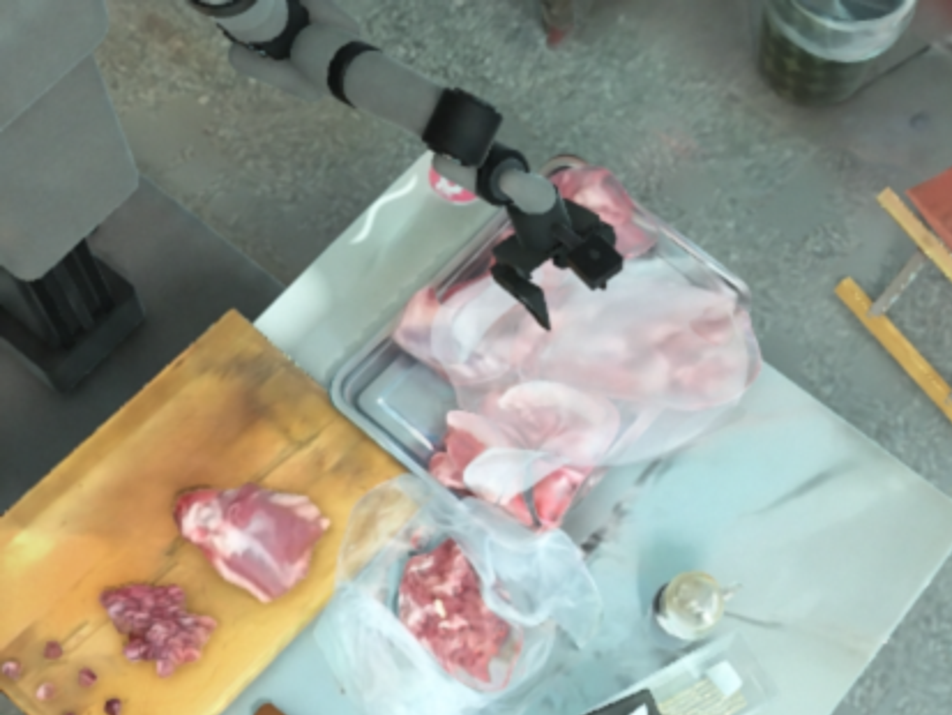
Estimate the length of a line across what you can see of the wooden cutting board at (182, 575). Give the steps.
True size ≈ 32.9 cm
Endpoints: (64, 459), (270, 661)
Apparent size = sqrt((270 - 64)^2 + (661 - 459)^2) = 289 px
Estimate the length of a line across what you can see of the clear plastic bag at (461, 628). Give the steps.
True size ≈ 27.5 cm
Endpoints: (334, 579), (569, 670)
Apparent size = sqrt((569 - 334)^2 + (670 - 579)^2) = 252 px
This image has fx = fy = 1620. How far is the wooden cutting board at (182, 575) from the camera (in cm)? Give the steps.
Distance from the camera = focal length * true size / apparent size = 1620 * 32.9 / 289 = 184.4 cm
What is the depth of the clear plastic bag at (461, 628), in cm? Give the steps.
Distance from the camera = focal length * true size / apparent size = 1620 * 27.5 / 252 = 176.8 cm
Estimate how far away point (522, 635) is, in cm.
174.8
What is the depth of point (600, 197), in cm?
191.7
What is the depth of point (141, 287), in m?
2.17
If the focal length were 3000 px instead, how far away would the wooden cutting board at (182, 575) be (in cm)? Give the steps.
Distance from the camera = focal length * true size / apparent size = 3000 * 32.9 / 289 = 341.5 cm
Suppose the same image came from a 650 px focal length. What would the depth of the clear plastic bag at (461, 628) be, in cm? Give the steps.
Distance from the camera = focal length * true size / apparent size = 650 * 27.5 / 252 = 70.9 cm
